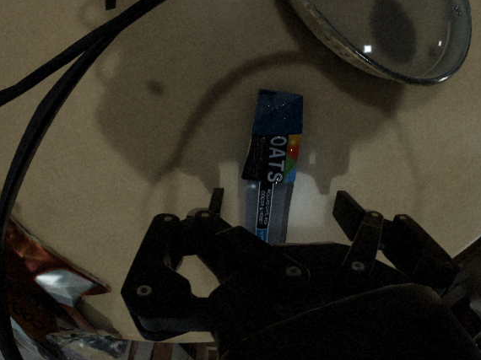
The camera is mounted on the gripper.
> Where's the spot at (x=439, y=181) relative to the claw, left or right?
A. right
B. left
A.
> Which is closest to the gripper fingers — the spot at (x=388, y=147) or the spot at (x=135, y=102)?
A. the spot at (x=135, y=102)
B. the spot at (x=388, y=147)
B.
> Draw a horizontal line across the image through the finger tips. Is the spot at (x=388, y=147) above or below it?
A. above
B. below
A.
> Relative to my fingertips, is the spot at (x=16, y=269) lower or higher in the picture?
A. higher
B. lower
B.
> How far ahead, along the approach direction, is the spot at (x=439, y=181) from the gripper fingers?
0.9 cm
